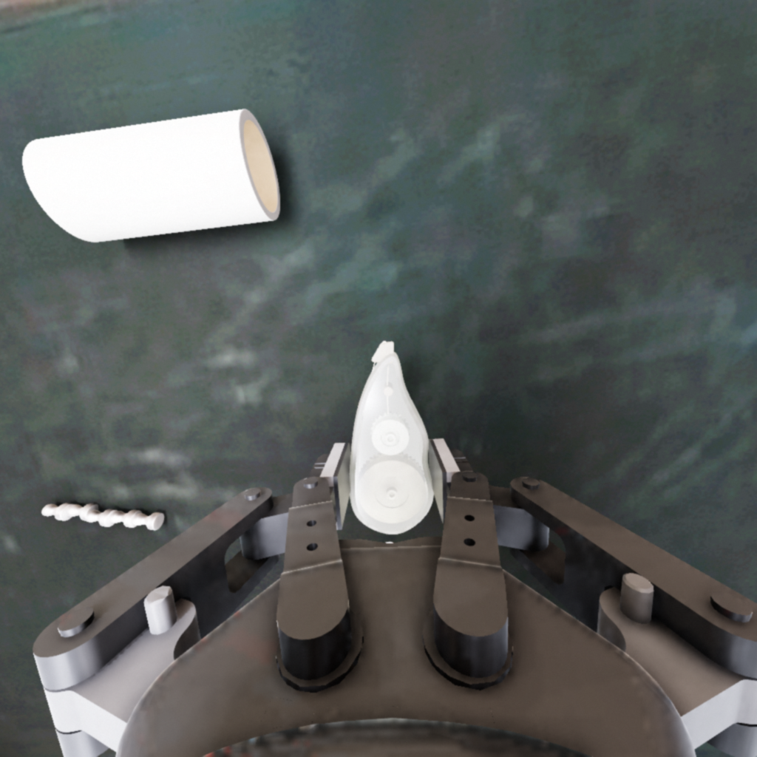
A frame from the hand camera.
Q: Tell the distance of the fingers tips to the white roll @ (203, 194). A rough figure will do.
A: About 0.15 metres.
